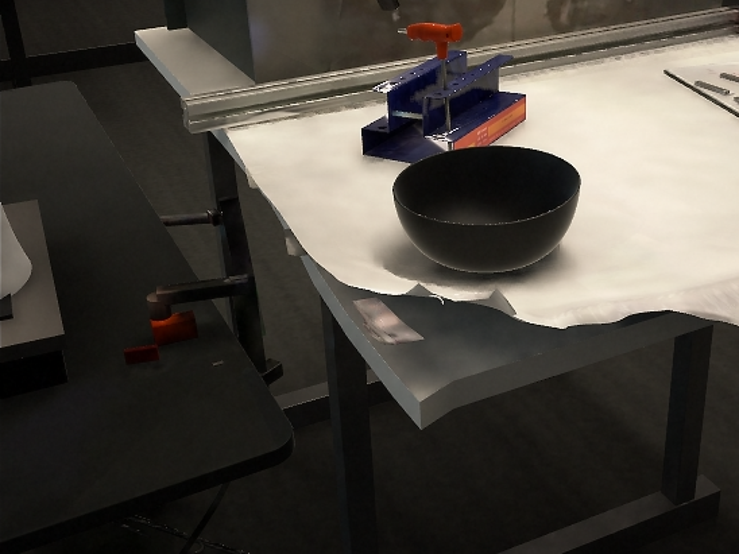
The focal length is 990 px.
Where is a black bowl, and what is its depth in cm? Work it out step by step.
Location: (514, 224)
Edge pixels: (396, 208), (575, 208)
Apparent size = 575 - 396 = 179 px
Actual size ≈ 15.6 cm
Distance = focal length × actual size / apparent size = 990 × 15.6 / 179 = 86.3 cm
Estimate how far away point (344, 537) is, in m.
1.50
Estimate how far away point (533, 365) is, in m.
0.76
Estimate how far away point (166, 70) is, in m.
1.54
